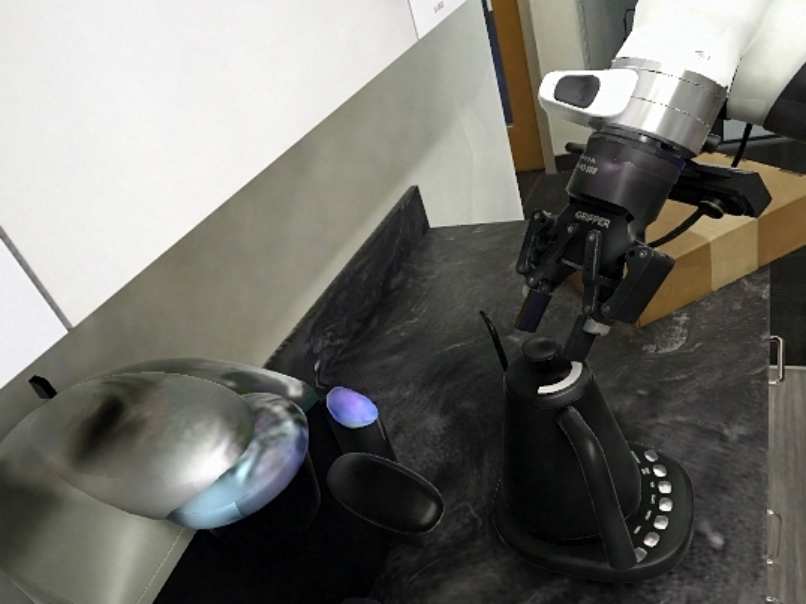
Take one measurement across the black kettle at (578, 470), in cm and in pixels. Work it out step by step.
Actual size: about 12.8 cm
Endpoints: (501, 470), (639, 470)
Size in the image = 639 - 501 = 138 px
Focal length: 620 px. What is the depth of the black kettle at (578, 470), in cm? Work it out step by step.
Depth = focal length * actual size / size in the image = 620 * 12.8 / 138 = 57.5 cm
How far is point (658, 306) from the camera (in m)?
0.846
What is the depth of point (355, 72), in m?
0.505
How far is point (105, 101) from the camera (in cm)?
31.4
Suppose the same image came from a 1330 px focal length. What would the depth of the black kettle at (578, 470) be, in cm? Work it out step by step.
Depth = focal length * actual size / size in the image = 1330 * 12.8 / 138 = 123.4 cm
